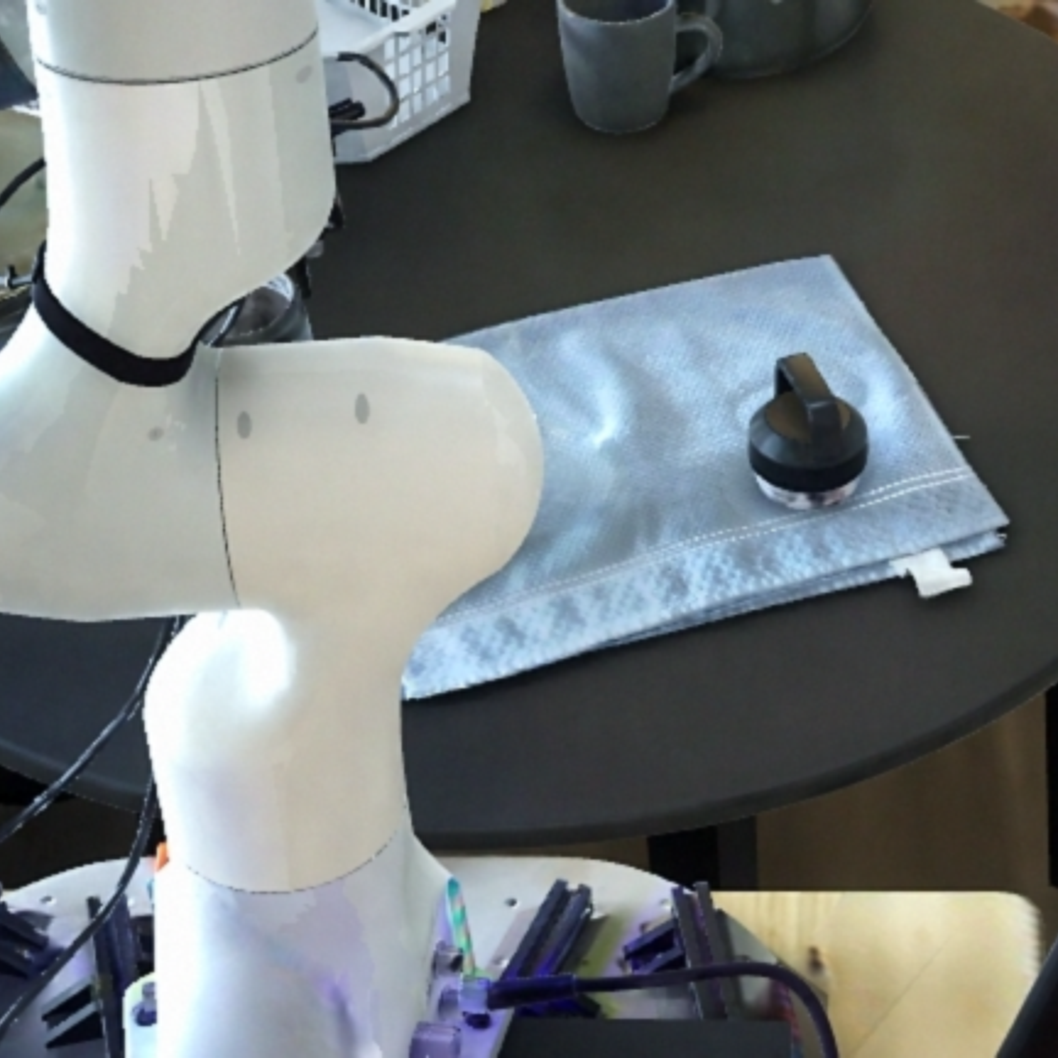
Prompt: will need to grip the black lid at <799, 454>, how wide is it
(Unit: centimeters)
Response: 8cm

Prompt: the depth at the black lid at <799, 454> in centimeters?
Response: 203cm

